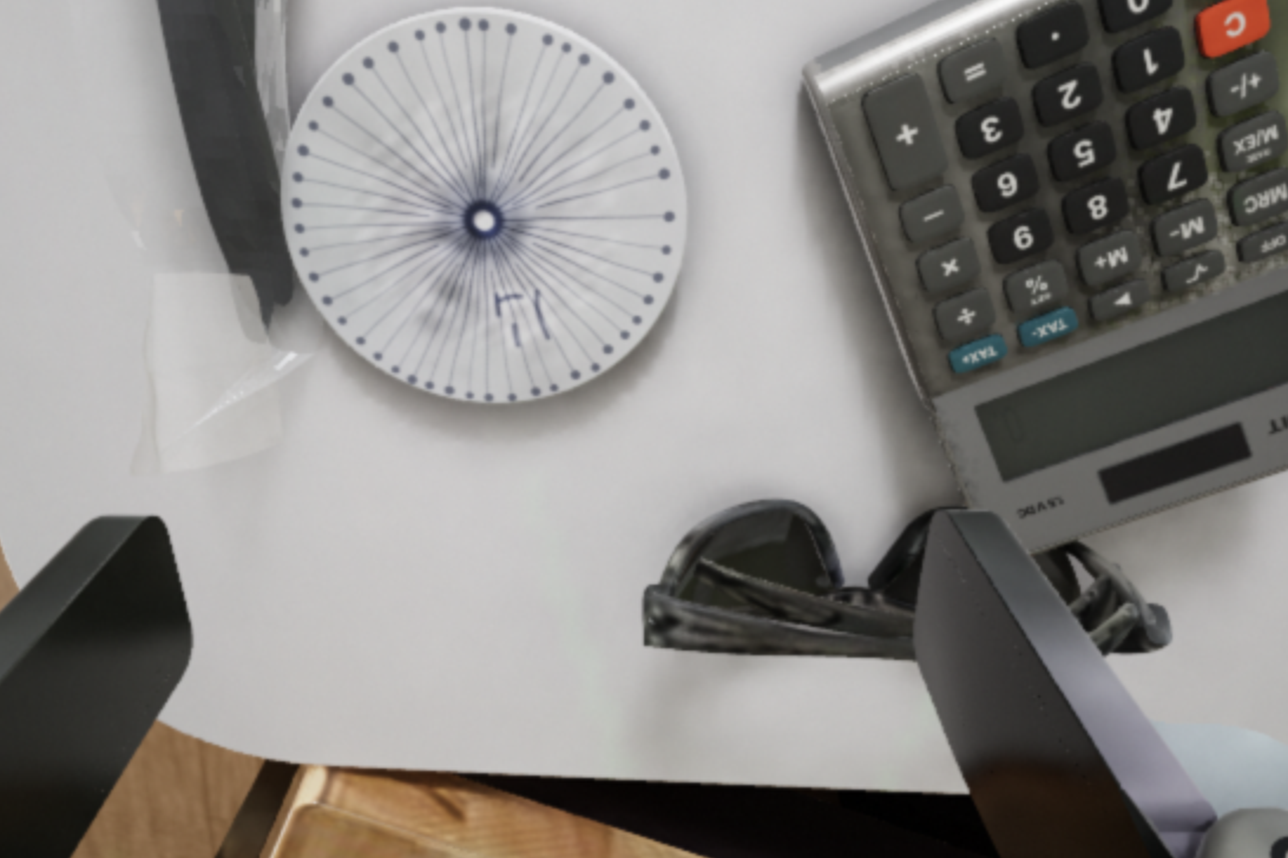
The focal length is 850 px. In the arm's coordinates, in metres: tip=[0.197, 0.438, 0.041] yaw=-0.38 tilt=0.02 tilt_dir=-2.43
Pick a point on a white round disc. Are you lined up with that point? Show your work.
White round disc: at (414, 220)
Spot straight below the gripper: (586, 238)
Offset right in the image: about -0.043 m
Offset up in the image: about 0.004 m
Image right, in the arm's axes = (cos(yaw), sin(yaw)) = (cos(-0.38), sin(-0.38)) = (0.929, -0.371)
Image up, in the arm's axes = (-sin(yaw), cos(yaw)) = (0.371, 0.929)
Move = offset right * image right + offset up * image up = -0.043 * (0.929, -0.371) + 0.004 * (0.371, 0.929) = (-0.038, 0.020) m
Goal = tip + move = (0.197, 0.438) + (-0.038, 0.020) = (0.159, 0.458) m
Distance to move = sqrt((-0.038)^2 + 0.020^2) = 0.043 m
Lined up (within 0.02 m)? 0.043 >= 0.02, so no
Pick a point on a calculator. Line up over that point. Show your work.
Calculator: at (1020, 182)
Spot straight below the gripper: (586, 238)
Offset right in the image: about 0.102 m
Offset up in the image: about 0.016 m
Image right, in the arm's axes = (cos(yaw), sin(yaw)) = (cos(-0.38), sin(-0.38)) = (0.929, -0.371)
Image up, in the arm's axes = (-sin(yaw), cos(yaw)) = (0.371, 0.929)
Move = offset right * image right + offset up * image up = 0.102 * (0.929, -0.371) + 0.016 * (0.371, 0.929) = (0.101, -0.023) m
Goal = tip + move = (0.197, 0.438) + (0.101, -0.023) = (0.298, 0.415) m
Distance to move = sqrt(0.101^2 + (-0.023)^2) = 0.104 m
Lined up before moving (within 0.02 m)? 0.104 >= 0.02, so no
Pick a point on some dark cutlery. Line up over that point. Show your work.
Dark cutlery: at (211, 31)
Spot straight below the gripper: (586, 238)
Offset right in the image: about -0.079 m
Offset up in the image: about 0.050 m
Image right, in the arm's axes = (cos(yaw), sin(yaw)) = (cos(-0.38), sin(-0.38)) = (0.929, -0.371)
Image up, in the arm's axes = (-sin(yaw), cos(yaw)) = (0.371, 0.929)
Move = offset right * image right + offset up * image up = -0.079 * (0.929, -0.371) + 0.050 * (0.371, 0.929) = (-0.055, 0.076) m
Goal = tip + move = (0.197, 0.438) + (-0.055, 0.076) = (0.142, 0.514) m
Distance to move = sqrt((-0.055)^2 + 0.076^2) = 0.094 m
Lined up before moving (within 0.02 m)? 0.094 >= 0.02, so no
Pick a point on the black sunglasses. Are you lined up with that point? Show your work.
Black sunglasses: at (751, 599)
Spot straight below the gripper: (586, 238)
Offset right in the image: about 0.042 m
Offset up in the image: about -0.082 m
Image right, in the arm's axes = (cos(yaw), sin(yaw)) = (cos(-0.38), sin(-0.38)) = (0.929, -0.371)
Image up, in the arm's axes = (-sin(yaw), cos(yaw)) = (0.371, 0.929)
Move = offset right * image right + offset up * image up = 0.042 * (0.929, -0.371) + (-0.082) * (0.371, 0.929) = (0.009, -0.092) m
Goal = tip + move = (0.197, 0.438) + (0.009, -0.092) = (0.206, 0.346) m
Distance to move = sqrt(0.009^2 + (-0.092)^2) = 0.092 m
Lined up (within 0.02 m)? 0.092 >= 0.02, so no
